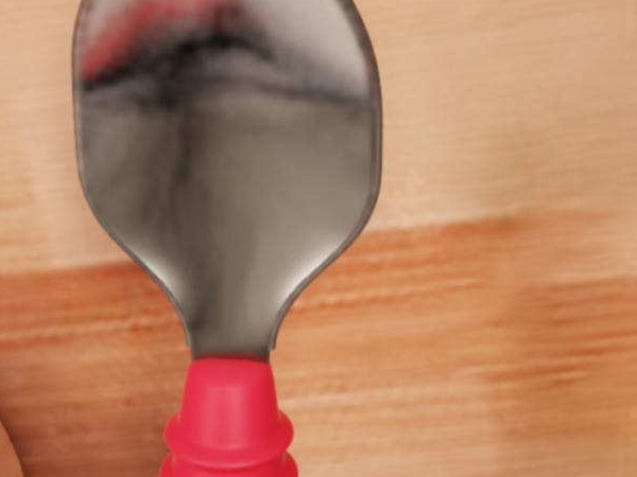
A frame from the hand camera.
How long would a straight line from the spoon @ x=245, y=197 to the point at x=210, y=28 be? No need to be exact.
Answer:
2 centimetres
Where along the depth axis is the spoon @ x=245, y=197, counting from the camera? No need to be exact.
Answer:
13 centimetres
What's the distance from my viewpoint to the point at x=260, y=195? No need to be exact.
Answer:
13 centimetres
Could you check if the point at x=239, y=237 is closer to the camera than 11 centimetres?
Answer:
no
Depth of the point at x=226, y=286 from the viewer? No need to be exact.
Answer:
14 centimetres
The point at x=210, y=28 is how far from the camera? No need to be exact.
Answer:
12 centimetres
